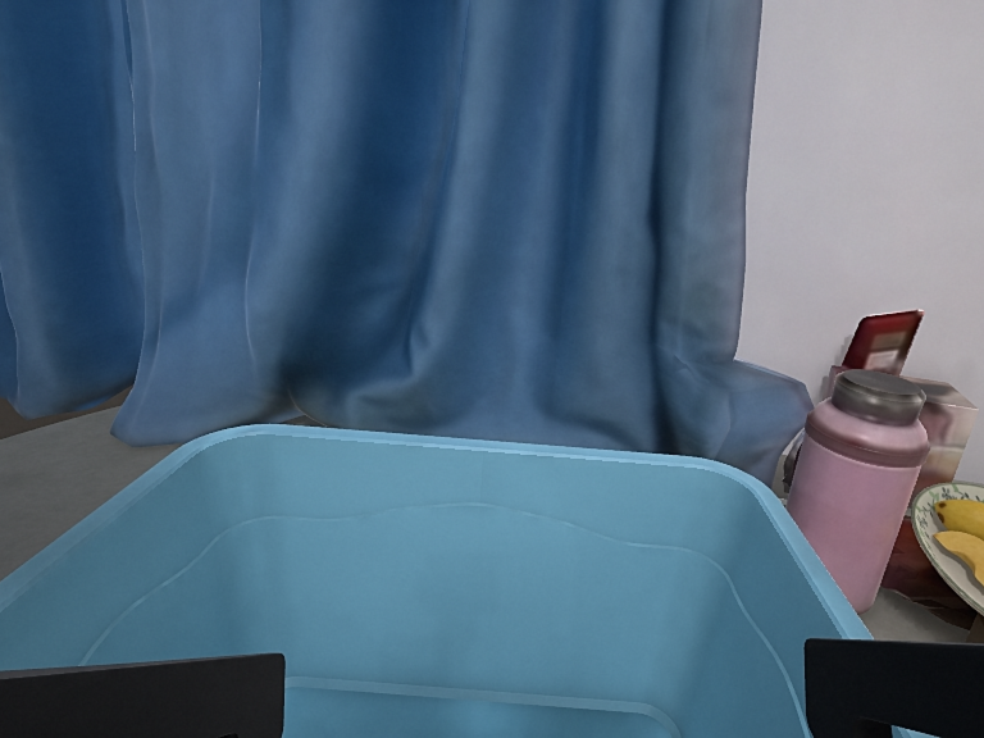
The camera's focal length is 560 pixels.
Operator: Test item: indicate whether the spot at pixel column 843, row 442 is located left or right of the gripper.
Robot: Right
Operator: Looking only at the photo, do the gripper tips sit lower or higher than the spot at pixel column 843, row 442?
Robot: Lower
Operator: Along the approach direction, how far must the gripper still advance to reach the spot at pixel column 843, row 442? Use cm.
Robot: 30.0 centimeters
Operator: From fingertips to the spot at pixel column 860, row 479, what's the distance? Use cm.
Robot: 37.7 centimeters
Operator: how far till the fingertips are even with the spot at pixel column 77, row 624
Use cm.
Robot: 11.6 centimeters
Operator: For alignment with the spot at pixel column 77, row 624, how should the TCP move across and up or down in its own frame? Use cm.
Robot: Left by 17.4 centimeters, down by 3.4 centimeters
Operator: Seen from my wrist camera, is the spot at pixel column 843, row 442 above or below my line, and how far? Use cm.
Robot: Up by 2.0 centimeters
